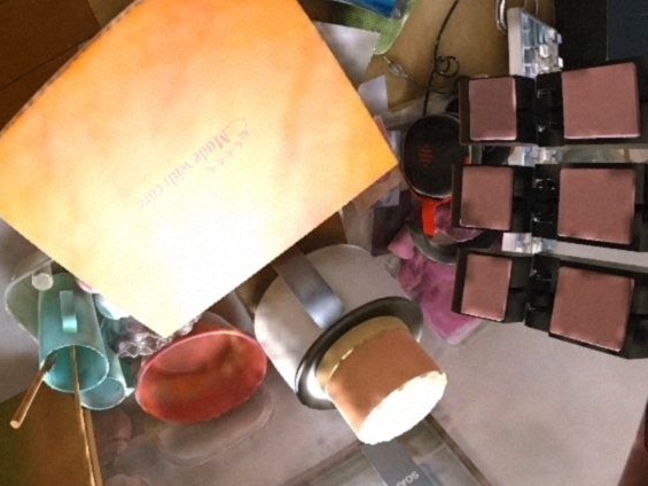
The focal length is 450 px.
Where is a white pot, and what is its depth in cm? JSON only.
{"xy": [295, 290], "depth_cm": 42.5}
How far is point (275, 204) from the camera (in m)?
0.406
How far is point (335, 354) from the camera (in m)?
0.428
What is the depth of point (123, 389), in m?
0.475
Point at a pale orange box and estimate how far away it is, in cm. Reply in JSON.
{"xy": [195, 188], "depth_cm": 37.5}
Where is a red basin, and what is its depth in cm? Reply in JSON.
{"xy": [200, 368], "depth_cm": 66.2}
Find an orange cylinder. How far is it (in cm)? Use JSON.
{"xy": [398, 366], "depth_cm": 39.0}
